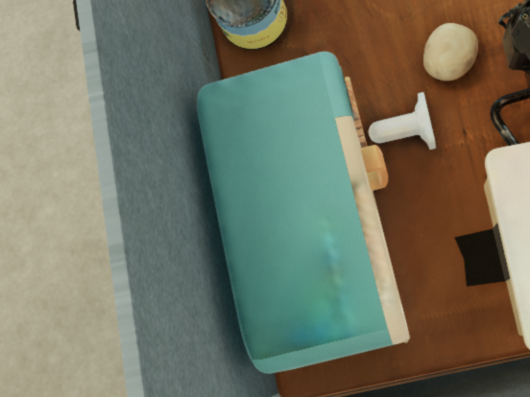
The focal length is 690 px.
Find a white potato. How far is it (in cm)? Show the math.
Location: (453, 44)
Opposite edges: (443, 80), (457, 24)
Apparent size = √((457 - 443)² + (80 - 24)²) = 58 px
Physical size ≈ 5.2 cm
Distance = focal length · physical size / apparent size = 690 · 5.2 / 58 = 61.9 cm
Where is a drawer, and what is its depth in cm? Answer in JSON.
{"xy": [507, 135], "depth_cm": 56.6}
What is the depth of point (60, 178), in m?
1.361
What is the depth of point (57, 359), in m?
1.290
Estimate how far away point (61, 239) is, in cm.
133.6
